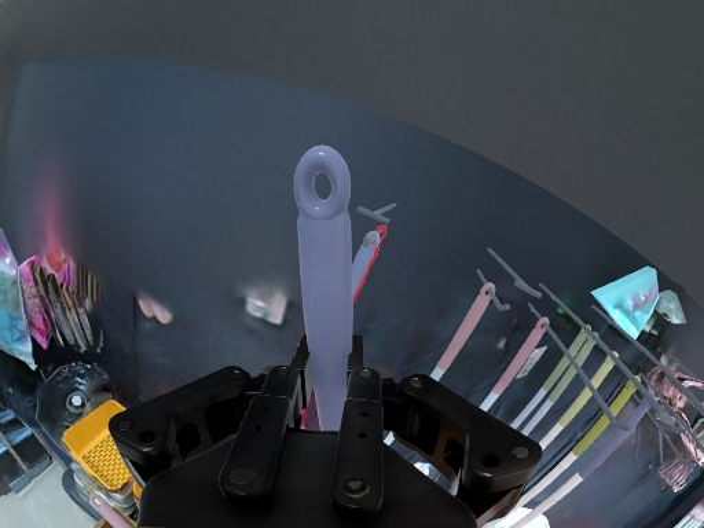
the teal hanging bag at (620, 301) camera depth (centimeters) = 35
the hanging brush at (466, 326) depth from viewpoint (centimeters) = 43
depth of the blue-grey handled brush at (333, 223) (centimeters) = 11
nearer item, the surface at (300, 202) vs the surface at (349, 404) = surface at (349, 404)
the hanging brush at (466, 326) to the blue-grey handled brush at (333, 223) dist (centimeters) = 38
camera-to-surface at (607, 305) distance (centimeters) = 36
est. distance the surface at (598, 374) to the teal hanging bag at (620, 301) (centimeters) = 12
